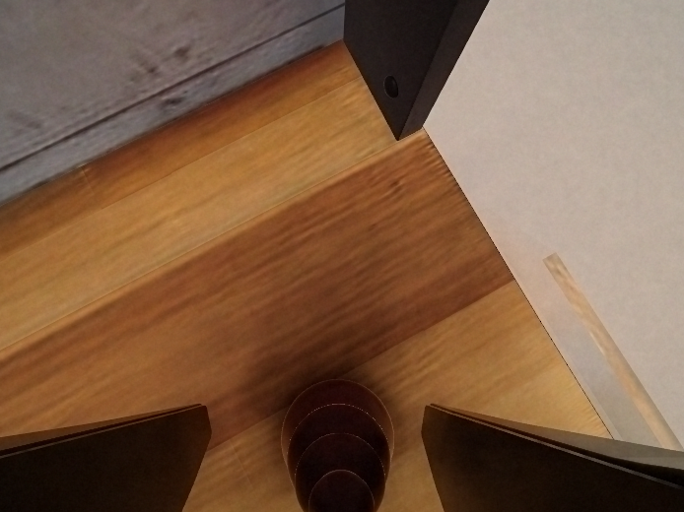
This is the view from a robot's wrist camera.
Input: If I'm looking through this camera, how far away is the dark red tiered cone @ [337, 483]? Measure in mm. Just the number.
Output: 65
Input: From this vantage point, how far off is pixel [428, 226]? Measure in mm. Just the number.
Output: 118
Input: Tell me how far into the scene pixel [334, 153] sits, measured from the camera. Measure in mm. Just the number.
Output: 120
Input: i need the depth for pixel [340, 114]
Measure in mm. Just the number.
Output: 122
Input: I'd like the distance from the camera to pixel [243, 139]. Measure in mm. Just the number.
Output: 120
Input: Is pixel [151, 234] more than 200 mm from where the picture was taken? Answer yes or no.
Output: no
